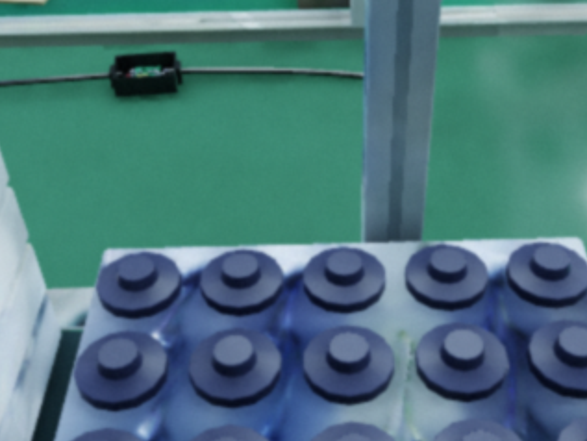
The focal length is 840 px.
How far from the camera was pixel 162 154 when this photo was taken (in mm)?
785

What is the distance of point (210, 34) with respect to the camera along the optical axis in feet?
3.070

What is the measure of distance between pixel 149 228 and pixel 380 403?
329mm

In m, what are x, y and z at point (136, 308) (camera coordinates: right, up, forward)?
(-0.090, -0.050, 0.483)

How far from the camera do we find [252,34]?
93.5 cm

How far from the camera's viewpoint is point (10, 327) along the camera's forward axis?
502 mm

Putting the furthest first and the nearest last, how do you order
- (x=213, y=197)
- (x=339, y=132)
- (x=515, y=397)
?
(x=339, y=132) → (x=213, y=197) → (x=515, y=397)

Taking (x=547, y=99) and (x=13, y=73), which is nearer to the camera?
(x=547, y=99)

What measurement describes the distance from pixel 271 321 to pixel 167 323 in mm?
60

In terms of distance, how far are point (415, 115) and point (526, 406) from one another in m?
0.174

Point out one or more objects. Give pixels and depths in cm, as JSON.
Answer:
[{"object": "black module", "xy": [149, 80], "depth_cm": 85.1}]

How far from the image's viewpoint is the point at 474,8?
0.951m

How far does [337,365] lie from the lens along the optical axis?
0.436m

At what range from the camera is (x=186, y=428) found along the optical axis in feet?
1.404

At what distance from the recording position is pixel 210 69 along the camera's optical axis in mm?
872

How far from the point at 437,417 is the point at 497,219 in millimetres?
304

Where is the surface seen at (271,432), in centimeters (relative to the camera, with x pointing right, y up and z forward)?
(-1.1, -10.7, 42.4)

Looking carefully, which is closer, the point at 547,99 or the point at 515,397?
the point at 515,397
